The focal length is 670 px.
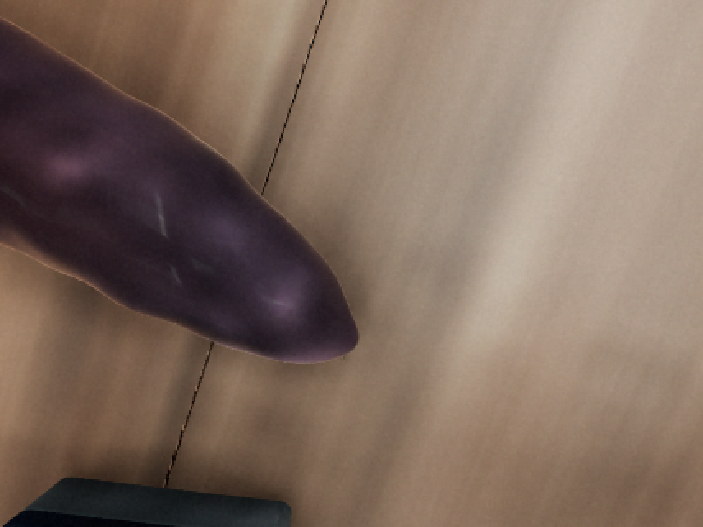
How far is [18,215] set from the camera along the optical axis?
133 millimetres

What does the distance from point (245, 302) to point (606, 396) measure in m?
0.09

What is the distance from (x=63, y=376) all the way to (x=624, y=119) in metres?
0.15

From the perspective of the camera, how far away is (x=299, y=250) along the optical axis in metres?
0.15

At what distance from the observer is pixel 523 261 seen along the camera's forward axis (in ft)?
0.53

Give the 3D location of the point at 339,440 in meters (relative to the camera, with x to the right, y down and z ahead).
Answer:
(-0.003, 0.045, 0.170)

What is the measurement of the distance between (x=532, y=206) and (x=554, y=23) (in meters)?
0.04

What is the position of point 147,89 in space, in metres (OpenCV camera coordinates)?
(-0.048, -0.041, 0.167)

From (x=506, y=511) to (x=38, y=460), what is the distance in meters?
0.12

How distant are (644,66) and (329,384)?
10.7cm

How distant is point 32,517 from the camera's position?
154 millimetres

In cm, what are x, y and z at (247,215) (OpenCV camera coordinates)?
(-2.1, -0.9, 14.2)

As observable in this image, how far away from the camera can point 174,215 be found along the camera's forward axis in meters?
0.13

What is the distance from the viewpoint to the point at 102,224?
0.13 metres

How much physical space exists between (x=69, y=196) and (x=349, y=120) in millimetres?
64

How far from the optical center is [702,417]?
15.9 cm

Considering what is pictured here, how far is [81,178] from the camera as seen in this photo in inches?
5.17

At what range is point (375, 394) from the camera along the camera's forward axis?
0.17m
